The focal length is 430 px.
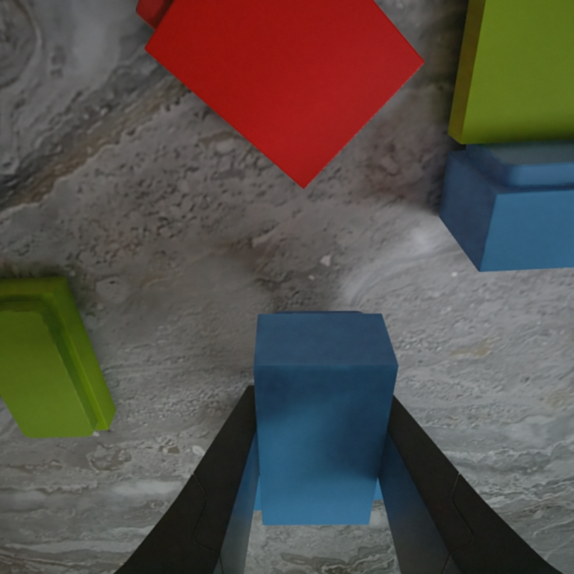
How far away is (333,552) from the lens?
23.8 centimetres

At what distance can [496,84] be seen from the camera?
0.094 metres

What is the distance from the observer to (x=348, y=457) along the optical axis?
110 millimetres

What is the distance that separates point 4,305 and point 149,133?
69 millimetres

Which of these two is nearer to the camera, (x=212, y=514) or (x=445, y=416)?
(x=212, y=514)

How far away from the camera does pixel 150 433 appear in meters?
0.181

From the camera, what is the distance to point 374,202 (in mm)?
124

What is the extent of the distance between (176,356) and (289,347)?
0.073 meters

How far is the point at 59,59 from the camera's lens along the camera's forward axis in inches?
4.08

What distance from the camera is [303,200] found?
0.406ft

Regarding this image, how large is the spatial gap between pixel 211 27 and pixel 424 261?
91 mm

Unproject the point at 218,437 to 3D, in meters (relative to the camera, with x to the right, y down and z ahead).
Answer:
(-0.016, 0.036, 0.102)

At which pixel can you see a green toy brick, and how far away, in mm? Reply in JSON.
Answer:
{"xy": [72, 379], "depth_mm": 144}

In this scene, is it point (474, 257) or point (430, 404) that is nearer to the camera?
point (474, 257)

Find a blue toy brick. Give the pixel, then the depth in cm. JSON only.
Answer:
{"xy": [335, 358], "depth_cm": 9.5}

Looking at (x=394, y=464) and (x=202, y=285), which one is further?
(x=202, y=285)

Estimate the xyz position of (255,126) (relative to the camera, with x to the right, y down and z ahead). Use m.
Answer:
(-0.006, -0.031, 0.082)

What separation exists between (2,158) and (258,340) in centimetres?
8.7

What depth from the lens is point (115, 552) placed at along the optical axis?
0.238 m
